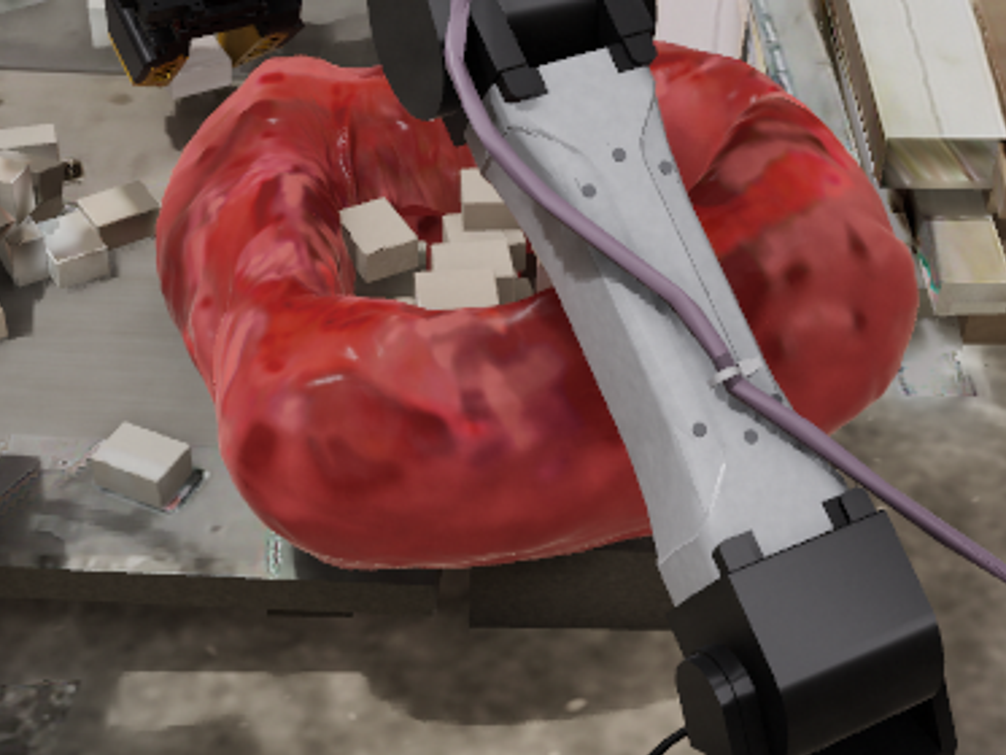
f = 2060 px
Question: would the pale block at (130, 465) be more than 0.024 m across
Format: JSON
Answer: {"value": true}

